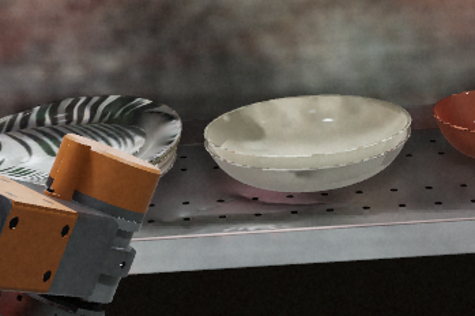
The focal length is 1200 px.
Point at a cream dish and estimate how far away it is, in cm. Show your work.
Pixel: (256, 139)
Edge pixels: (204, 132), (405, 132)
Size in pixels = 405 - 204 = 201 px
Real size ≈ 21.6 cm
Depth = focal length · real size / size in pixels = 1200 · 21.6 / 201 = 129.0 cm
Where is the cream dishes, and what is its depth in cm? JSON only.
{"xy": [361, 169], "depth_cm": 122.1}
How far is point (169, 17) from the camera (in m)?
1.406
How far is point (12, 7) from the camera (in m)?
1.404
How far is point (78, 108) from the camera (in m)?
1.388
